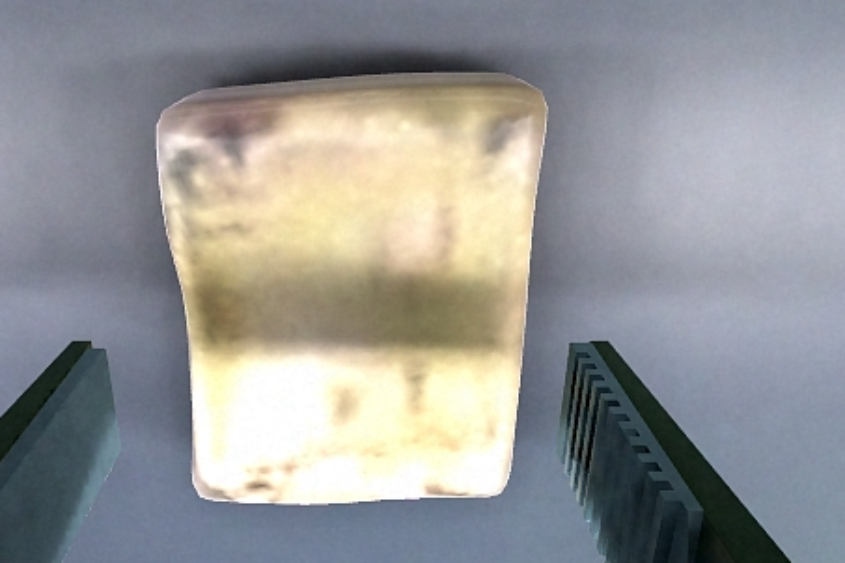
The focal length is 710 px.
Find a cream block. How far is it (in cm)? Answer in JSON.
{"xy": [381, 353], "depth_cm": 15.0}
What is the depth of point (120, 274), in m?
0.17
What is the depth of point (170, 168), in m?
0.14
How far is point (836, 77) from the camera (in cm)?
15.3
